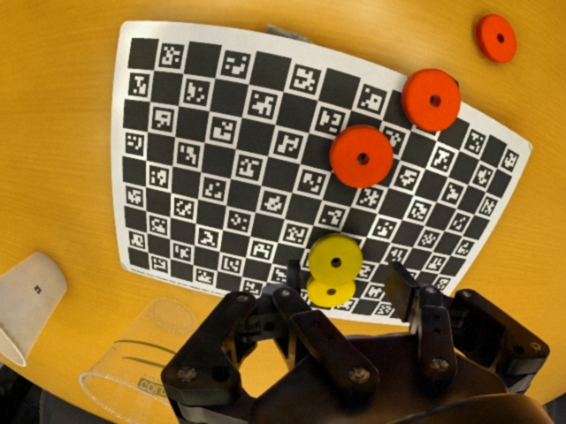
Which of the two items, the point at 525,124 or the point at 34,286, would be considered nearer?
the point at 525,124

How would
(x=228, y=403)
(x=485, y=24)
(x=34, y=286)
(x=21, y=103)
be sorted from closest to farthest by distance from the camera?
(x=228, y=403)
(x=485, y=24)
(x=21, y=103)
(x=34, y=286)

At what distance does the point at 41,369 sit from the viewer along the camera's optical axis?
37.4 cm

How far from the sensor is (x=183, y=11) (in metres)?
0.139

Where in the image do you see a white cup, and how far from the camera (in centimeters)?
(26, 285), 18.1 centimeters

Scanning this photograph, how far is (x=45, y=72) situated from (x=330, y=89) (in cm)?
22.9

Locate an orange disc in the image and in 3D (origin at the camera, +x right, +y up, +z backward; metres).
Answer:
(497, 29), at (0.152, 0.130, -0.123)

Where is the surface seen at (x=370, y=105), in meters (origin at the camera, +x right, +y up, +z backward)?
(0.051, 0.061, -0.146)

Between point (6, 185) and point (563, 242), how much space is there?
2.098 ft

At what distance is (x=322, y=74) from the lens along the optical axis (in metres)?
0.139

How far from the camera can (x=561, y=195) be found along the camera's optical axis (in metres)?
0.183

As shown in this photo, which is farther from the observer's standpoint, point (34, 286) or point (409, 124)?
point (34, 286)

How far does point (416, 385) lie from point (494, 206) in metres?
0.175

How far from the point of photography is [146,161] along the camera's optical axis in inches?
6.61

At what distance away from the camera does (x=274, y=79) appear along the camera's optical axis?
0.464 ft

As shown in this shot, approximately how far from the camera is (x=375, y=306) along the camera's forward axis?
22.5 cm

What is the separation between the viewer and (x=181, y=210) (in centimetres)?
18.5

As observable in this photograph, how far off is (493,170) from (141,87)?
0.246m

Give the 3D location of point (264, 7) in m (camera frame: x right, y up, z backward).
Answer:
(-0.011, 0.127, -0.139)
